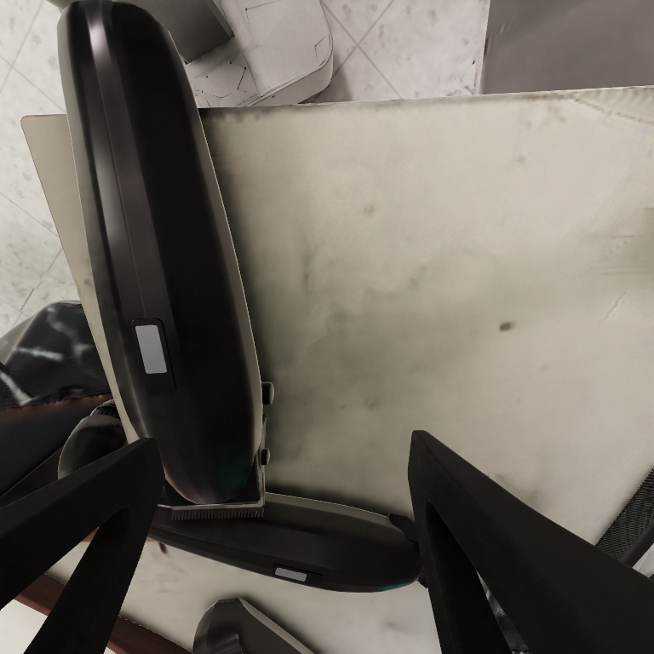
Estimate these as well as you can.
How far back from the lens is the black clipper at x=139, y=158 in centimetres? Answer in a sentence.
The black clipper at x=139, y=158 appears at a camera distance of 9.2 cm.
The spot at x=166, y=230 — depth in centimetres? Answer in a sentence.
The spot at x=166, y=230 has a depth from the camera of 9.9 cm.
What's the camera's distance to the spot at x=639, y=473 in centimetres? Answer in a sentence.
Relative to the camera, the spot at x=639, y=473 sits at a depth of 18.6 cm.
How far off is the spot at x=571, y=329 from whoever took this picture in centimetres? Answer in a sentence.
The range from the camera to the spot at x=571, y=329 is 15.2 cm.
what is distance of the spot at x=38, y=261 to the camera
In centimetres, please. Answer in a sentence.
The photo places the spot at x=38, y=261 at a depth of 115.1 cm.
Tell me the distance between the camera and the spot at x=461, y=445. In centimetres, please. Answer in a sentence.
The spot at x=461, y=445 appears at a camera distance of 17.9 cm.
How far is the spot at x=90, y=295 from me, looking through this camera in centimetres? Answer in a sentence.
The distance between the lens and the spot at x=90, y=295 is 14.7 cm.
